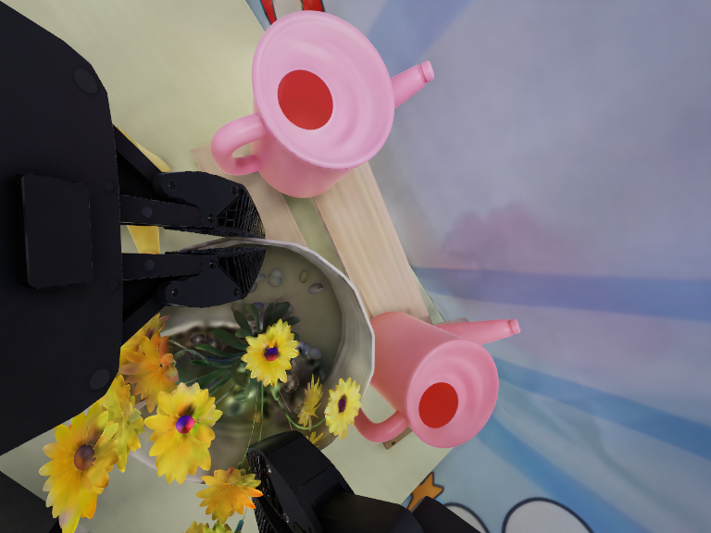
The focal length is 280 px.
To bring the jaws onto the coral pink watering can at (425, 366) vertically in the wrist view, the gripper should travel 3.9 inches down.
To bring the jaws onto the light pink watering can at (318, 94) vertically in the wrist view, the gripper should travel 5.6 inches up.
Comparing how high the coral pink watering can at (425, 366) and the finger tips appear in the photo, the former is lower.
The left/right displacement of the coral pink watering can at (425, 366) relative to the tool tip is 4.8 inches to the right.
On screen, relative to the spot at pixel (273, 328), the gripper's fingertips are higher.
